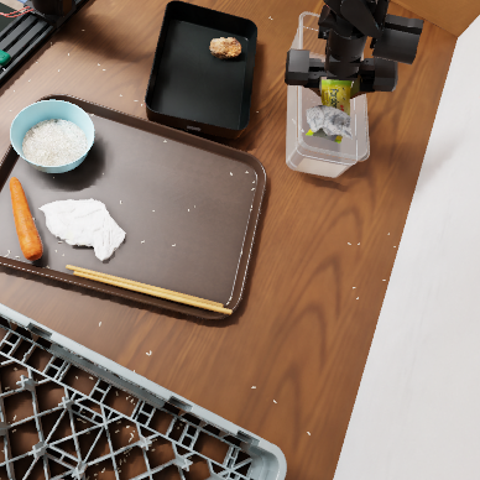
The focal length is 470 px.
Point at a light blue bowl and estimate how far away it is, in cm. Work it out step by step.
Pixel: (60, 113)
Edges: (19, 112), (85, 156)
Size in pixels = sqrt((85 - 19)^2 + (156 - 112)^2) = 79 px
True size ≈ 12.4 cm
Depth = focal length * true size / size in pixels = 470 * 12.4 / 79 = 73.8 cm
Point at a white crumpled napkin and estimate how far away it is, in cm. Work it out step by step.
Pixel: (95, 225)
Edges: (47, 204), (122, 241)
Size in pixels = sqrt((122 - 47)^2 + (241 - 204)^2) = 84 px
True size ≈ 12.6 cm
Depth = focal length * true size / size in pixels = 470 * 12.6 / 84 = 70.5 cm
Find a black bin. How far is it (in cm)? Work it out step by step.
Pixel: (181, 71)
Edges: (153, 58), (252, 81)
Size in pixels = sqrt((252 - 153)^2 + (81 - 58)^2) = 102 px
True size ≈ 18.7 cm
Depth = focal length * true size / size in pixels = 470 * 18.7 / 102 = 86.2 cm
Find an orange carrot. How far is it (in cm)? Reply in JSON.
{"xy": [29, 251], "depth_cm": 65.8}
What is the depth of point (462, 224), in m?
0.696
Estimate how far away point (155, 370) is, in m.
0.668
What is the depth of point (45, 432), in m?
0.600
